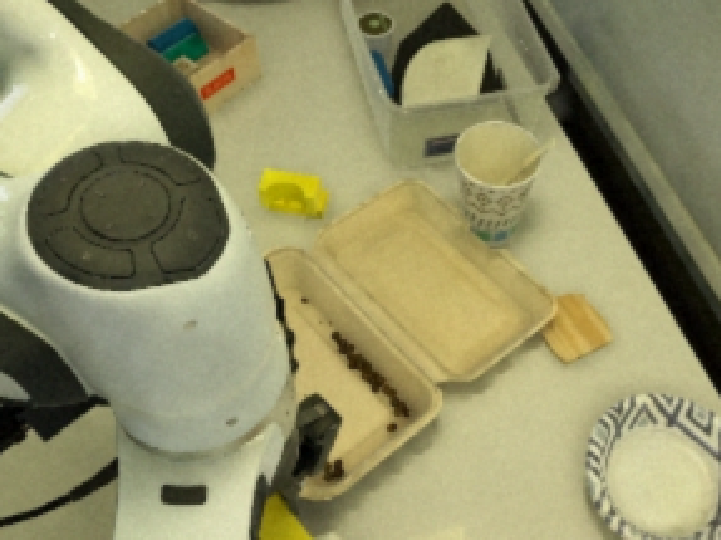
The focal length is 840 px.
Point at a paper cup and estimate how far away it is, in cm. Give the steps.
Pixel: (481, 169)
Opposite edges: (498, 120), (498, 245)
Size in pixels = 245 - 120 = 125 px
True size ≈ 13.3 cm
Distance from the camera = focal length · true size / size in pixels = 840 · 13.3 / 125 = 89.4 cm
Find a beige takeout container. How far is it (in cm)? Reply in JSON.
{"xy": [357, 275], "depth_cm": 86.2}
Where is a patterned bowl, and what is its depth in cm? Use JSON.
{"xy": [639, 445], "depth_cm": 78.1}
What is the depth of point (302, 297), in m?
0.85
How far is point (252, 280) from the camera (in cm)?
34.4
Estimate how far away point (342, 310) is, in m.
0.81
